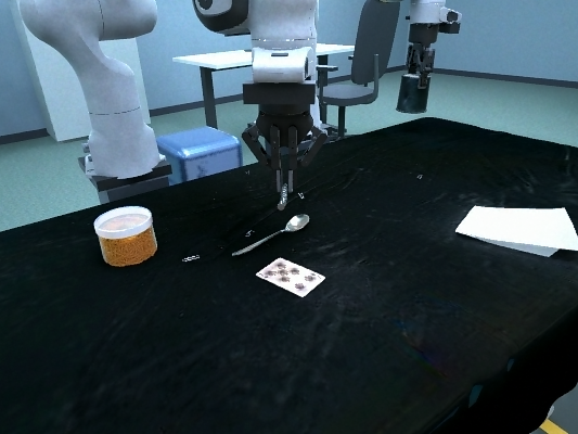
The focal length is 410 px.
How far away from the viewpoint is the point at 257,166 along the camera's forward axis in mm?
993

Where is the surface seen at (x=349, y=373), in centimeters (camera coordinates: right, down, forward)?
(6.4, 16.5, 43.3)

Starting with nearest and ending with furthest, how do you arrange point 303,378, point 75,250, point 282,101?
point 303,378 < point 282,101 < point 75,250

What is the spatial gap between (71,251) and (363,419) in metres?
0.529

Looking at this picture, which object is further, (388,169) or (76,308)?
(388,169)

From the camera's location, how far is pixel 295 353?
0.459 meters

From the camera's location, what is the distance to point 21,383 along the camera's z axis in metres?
0.427

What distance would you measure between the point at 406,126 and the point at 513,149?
0.319 metres

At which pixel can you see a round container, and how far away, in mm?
(112, 251), 609 mm

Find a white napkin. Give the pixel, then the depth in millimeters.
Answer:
(544, 226), 659 millimeters

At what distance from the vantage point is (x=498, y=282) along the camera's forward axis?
566 mm

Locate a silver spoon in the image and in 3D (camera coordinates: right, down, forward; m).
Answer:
(298, 221), at (0.017, 0.009, 0.723)

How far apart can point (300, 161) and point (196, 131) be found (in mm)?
720

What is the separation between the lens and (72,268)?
61.8 cm

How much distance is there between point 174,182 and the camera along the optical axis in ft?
3.833

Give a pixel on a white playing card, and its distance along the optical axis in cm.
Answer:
(292, 272), 59.3 cm

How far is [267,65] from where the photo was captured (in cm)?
48.7

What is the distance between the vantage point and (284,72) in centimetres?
48.5

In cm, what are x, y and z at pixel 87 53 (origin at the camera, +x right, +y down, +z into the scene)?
(-39.1, -31.6, 78.2)

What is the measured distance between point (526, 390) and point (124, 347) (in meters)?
0.490

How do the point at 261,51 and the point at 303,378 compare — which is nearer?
the point at 303,378
